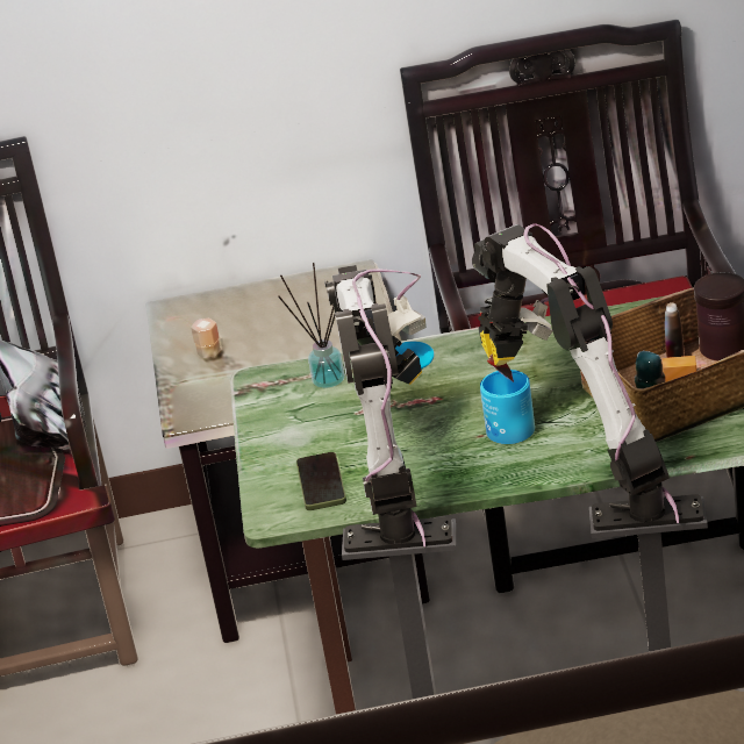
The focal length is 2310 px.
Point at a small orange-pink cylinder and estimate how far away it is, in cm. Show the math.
Location: (206, 342)
Edges: (202, 318), (210, 357)
Apparent size = √((210 - 202)² + (357 - 318)²) = 40 px
Real size ≈ 9.0 cm
Distance = focal length · real size / apparent size = 2310 · 9.0 / 40 = 519.8 cm
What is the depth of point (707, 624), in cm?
510.1
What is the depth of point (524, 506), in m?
5.55
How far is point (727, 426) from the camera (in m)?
4.43
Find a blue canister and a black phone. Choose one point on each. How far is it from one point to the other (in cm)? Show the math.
Blue canister: pixel (506, 423), depth ≈ 444.5 cm
Black phone: pixel (331, 491), depth ≈ 440.6 cm
Gap in the image plane ≈ 35.9 cm
Depth gap = 444.5 - 440.6 = 3.9 cm
Straight-line distance = √(gap in the image plane² + depth gap²) = √(35.9² + 3.9²) = 36.1 cm
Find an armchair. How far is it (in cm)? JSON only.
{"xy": [538, 94], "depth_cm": 522.7}
